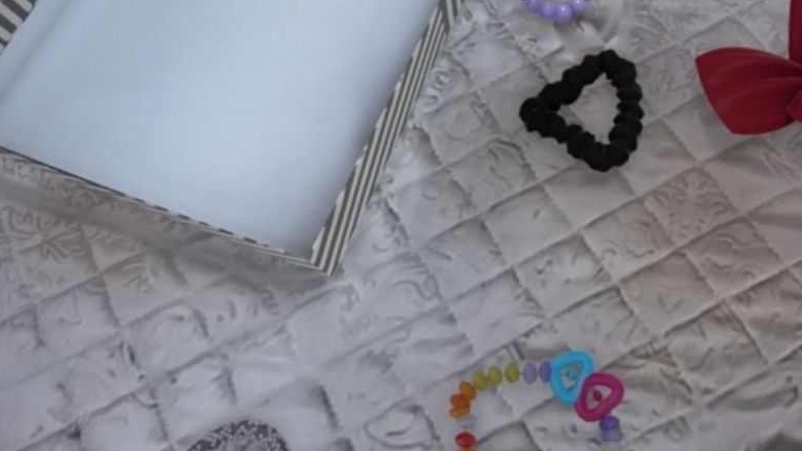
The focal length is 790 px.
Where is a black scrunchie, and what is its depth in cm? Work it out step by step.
Location: (586, 74)
Opposite edges: (555, 81), (641, 131)
Size in the image = √((641 − 555)² + (131 − 81)²) = 99 px
Actual size ≈ 5.2 cm
Distance = focal length × actual size ÷ size in the image = 790 × 5.2 ÷ 99 = 41.5 cm
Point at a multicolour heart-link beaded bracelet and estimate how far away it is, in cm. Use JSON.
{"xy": [576, 397], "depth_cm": 35.4}
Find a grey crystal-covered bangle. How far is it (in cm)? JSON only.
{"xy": [266, 440], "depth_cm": 35.8}
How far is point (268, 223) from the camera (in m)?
0.406
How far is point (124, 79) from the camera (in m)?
0.450
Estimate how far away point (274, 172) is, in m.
0.418
